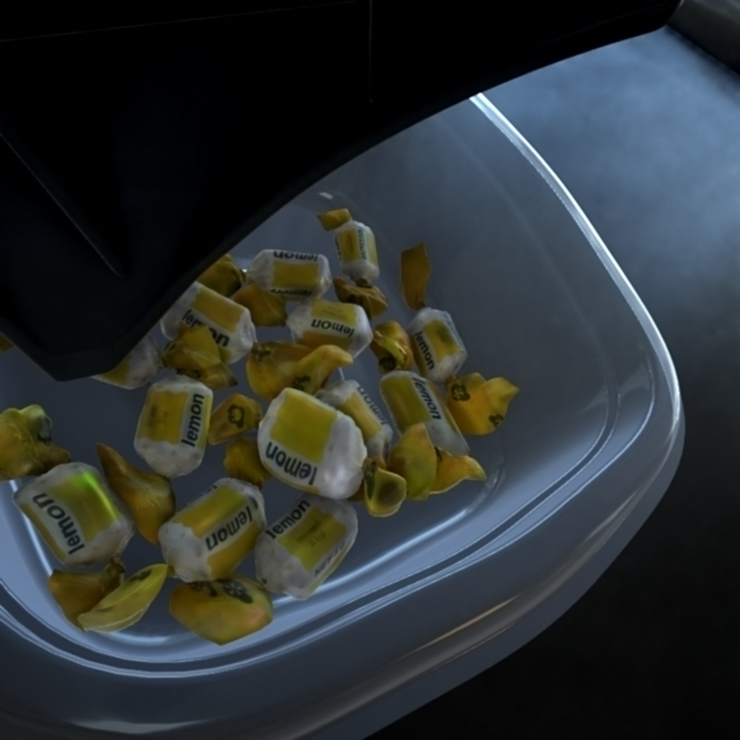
The depth of the point at [346, 258] is 178 mm.
The point at [117, 71] sits 66 mm from the camera.
The camera sees the sweet at pixel [477, 410] at a depth of 158 mm.
Of the two, the point at [711, 593] and the point at [265, 13], the farther is the point at [711, 593].
The distance from the camera to the point at [319, 485] is 123 mm.
The point at [562, 644] is at a depth of 147 mm.
The distance from the camera to the point at [410, 420] is 157 mm.
